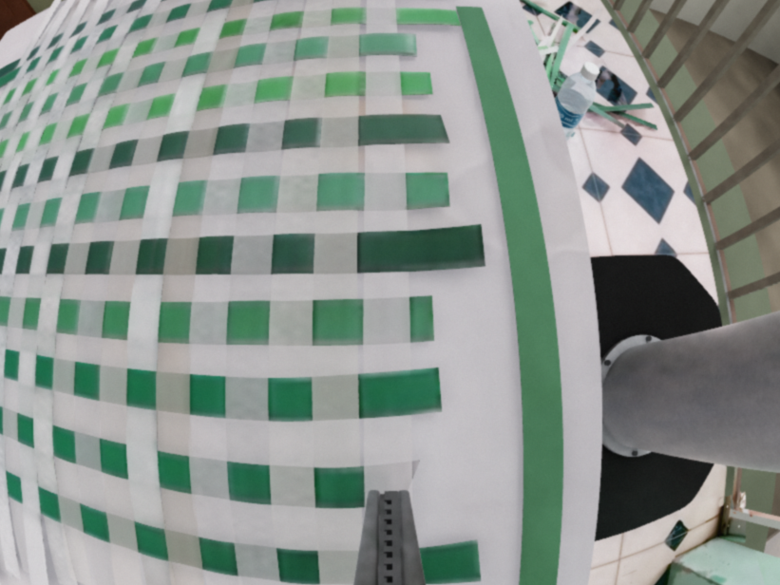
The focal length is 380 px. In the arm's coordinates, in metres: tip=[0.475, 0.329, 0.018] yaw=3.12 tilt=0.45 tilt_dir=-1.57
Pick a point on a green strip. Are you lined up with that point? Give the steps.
Green strip: pixel (541, 324)
Going straight down, the gripper lands at: (388, 495)
Offset right in the image ≈ 0.061 m
Offset up in the image ≈ 0.064 m
Image right, in the arm's axes = (cos(yaw), sin(yaw)) = (cos(3.12), sin(3.12)) = (-1.000, 0.022)
Image up, in the arm's axes = (-sin(yaw), cos(yaw)) = (-0.022, -1.000)
Move = offset right × image right + offset up × image up = 0.061 × (-1.000, 0.022) + 0.064 × (-0.022, -1.000) = (-0.062, -0.063) m
New position = tip + move = (0.475, 0.329) + (-0.062, -0.063) = (0.413, 0.266) m
Length of the move = √((-0.062)² + (-0.063)²) = 0.088 m
Lined up (within 0.02 m)? 0.088 ≥ 0.02, so no
